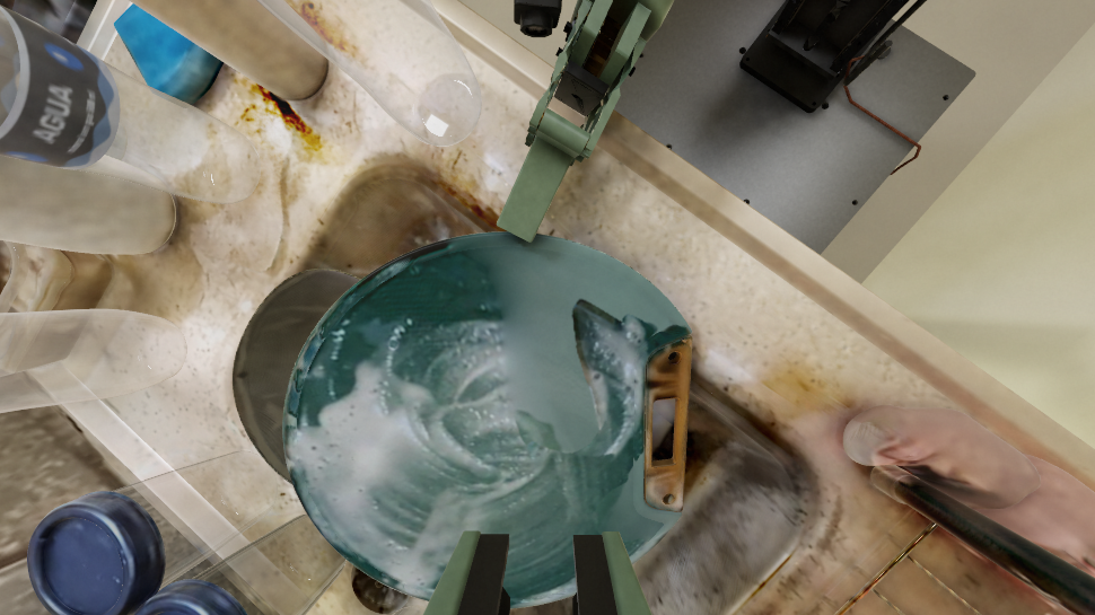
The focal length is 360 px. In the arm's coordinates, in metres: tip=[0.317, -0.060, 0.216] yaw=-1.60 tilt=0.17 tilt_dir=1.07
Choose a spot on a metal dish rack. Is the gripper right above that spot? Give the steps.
Metal dish rack: at (1048, 577)
Spot straight below the gripper: (583, 403)
Gap right in the image ~ 0.203 m
Gap up in the image ~ -0.046 m
Image right, in the arm's axes = (cos(yaw), sin(yaw)) = (cos(-1.60), sin(-1.60)) = (-0.029, -1.000)
Image up, in the arm's axes = (-sin(yaw), cos(yaw)) = (1.000, -0.029)
Move = gap right * image right + gap up * image up = 0.203 * (-0.029, -1.000) + (-0.046) * (1.000, -0.029) = (-0.052, -0.202) m
Goal = tip + move = (0.317, -0.060) + (-0.052, -0.202) = (0.265, -0.262) m
Length of the move = sqrt((-0.052)**2 + (-0.202)**2) = 0.209 m
Lined up (within 0.02 m)? 0.209 >= 0.02, so no
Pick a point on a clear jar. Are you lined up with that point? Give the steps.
Clear jar: at (187, 512)
Spot straight below the gripper: (583, 403)
Gap right in the image ~ -0.278 m
Gap up in the image ~ -0.077 m
Image right, in the arm's axes = (cos(yaw), sin(yaw)) = (cos(-1.60), sin(-1.60)) = (-0.029, -1.000)
Image up, in the arm's axes = (-sin(yaw), cos(yaw)) = (1.000, -0.029)
Move = gap right * image right + gap up * image up = -0.278 * (-0.029, -1.000) + (-0.077) * (1.000, -0.029) = (-0.069, 0.280) m
Goal = tip + move = (0.317, -0.060) + (-0.069, 0.280) = (0.248, 0.220) m
Length of the move = sqrt((-0.069)**2 + 0.280**2) = 0.288 m
Lined up (within 0.02 m)? 0.288 >= 0.02, so no
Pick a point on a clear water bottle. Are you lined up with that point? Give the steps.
Clear water bottle: at (185, 145)
Spot straight below the gripper: (583, 403)
Gap right in the image ~ -0.279 m
Gap up in the image ~ 0.184 m
Image right, in the arm's axes = (cos(yaw), sin(yaw)) = (cos(-1.60), sin(-1.60)) = (-0.029, -1.000)
Image up, in the arm's axes = (-sin(yaw), cos(yaw)) = (1.000, -0.029)
Move = gap right * image right + gap up * image up = -0.279 * (-0.029, -1.000) + 0.184 * (1.000, -0.029) = (0.192, 0.274) m
Goal = tip + move = (0.317, -0.060) + (0.192, 0.274) = (0.509, 0.214) m
Length of the move = sqrt(0.192**2 + 0.274**2) = 0.335 m
Lined up (within 0.02 m)? 0.335 >= 0.02, so no
